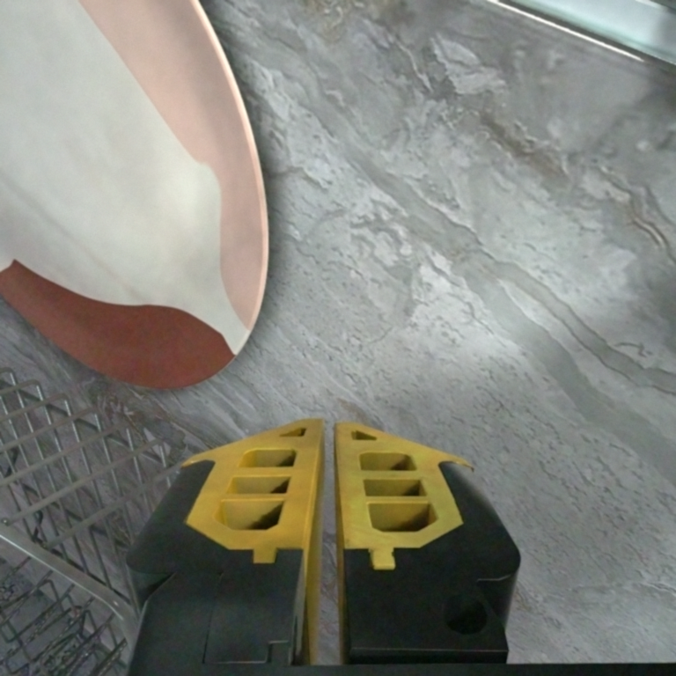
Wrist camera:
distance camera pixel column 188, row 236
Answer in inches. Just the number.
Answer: 11.0
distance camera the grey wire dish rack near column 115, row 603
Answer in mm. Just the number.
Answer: 235
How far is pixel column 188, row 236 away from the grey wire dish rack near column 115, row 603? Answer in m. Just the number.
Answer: 0.146
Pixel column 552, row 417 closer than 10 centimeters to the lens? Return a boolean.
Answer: False
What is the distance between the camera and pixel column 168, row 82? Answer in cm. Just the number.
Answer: 24.2
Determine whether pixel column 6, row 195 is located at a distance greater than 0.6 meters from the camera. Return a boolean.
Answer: False
